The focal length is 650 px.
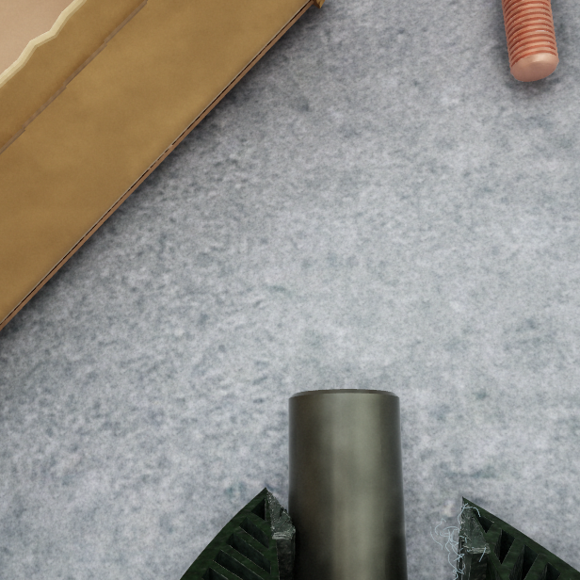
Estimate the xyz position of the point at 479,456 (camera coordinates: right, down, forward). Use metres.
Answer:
(0.036, 0.032, 0.122)

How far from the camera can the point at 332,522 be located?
0.09m

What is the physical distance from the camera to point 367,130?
0.479ft

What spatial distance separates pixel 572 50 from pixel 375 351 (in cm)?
7.8

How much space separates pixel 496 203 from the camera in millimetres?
135

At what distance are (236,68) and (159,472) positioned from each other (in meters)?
0.09

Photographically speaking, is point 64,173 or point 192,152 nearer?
point 64,173

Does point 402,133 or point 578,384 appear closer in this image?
point 578,384

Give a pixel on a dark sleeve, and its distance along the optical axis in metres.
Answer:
(336, 471), 0.093 metres

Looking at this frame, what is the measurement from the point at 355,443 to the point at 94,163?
0.08 meters

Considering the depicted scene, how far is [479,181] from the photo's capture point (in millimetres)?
137

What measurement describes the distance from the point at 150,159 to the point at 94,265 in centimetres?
2.8

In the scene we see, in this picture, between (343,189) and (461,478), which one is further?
(343,189)

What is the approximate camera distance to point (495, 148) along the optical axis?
5.44 inches

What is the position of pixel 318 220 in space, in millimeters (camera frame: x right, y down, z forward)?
(6, -15, 143)

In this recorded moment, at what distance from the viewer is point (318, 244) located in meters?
0.14

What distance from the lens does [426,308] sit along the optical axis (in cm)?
13.2

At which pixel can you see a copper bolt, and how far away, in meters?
(522, 9), 0.134 meters

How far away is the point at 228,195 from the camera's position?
0.491 feet
